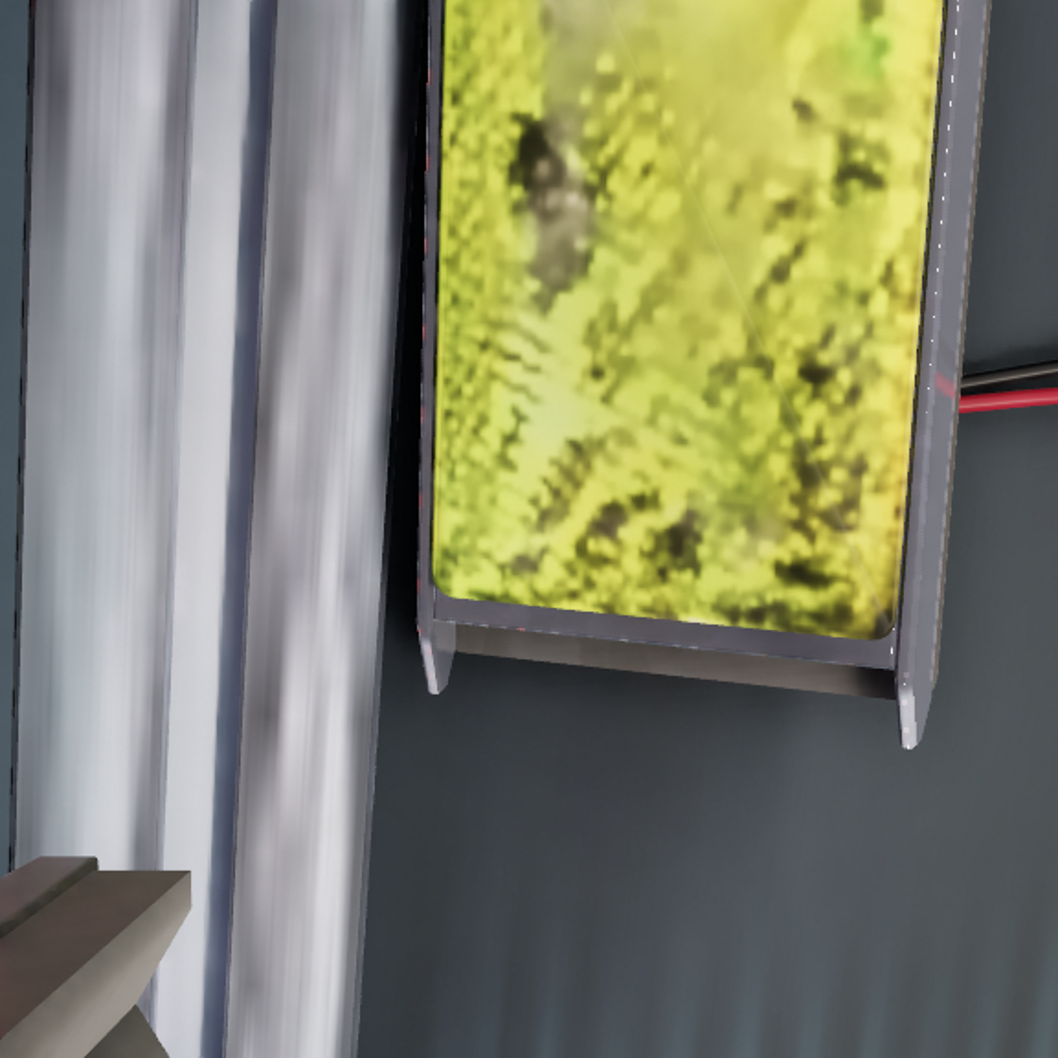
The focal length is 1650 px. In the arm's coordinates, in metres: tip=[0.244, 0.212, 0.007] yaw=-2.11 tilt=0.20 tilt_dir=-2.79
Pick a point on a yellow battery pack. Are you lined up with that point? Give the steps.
Yellow battery pack: pixel (665, 416)
Spot straight below the gripper: (592, 717)
Gap right in the picture ~ 0.006 m
Gap up in the picture ~ 0.041 m
Picture right, in the arm's axes = (cos(yaw), sin(yaw)) = (cos(-2.11), sin(-2.11)) = (-0.513, -0.858)
Picture up, in the arm's axes = (-sin(yaw), cos(yaw)) = (0.858, -0.513)
Move = gap right * picture right + gap up * picture up = 0.006 * (-0.513, -0.858) + 0.041 * (0.858, -0.513) = (0.032, -0.026) m
New position = tip + move = (0.244, 0.212) + (0.032, -0.026) = (0.276, 0.186) m
Distance to move = sqrt(0.032**2 + (-0.026)**2) = 0.041 m
Lined up (within 0.02 m)? 0.041 >= 0.02, so no
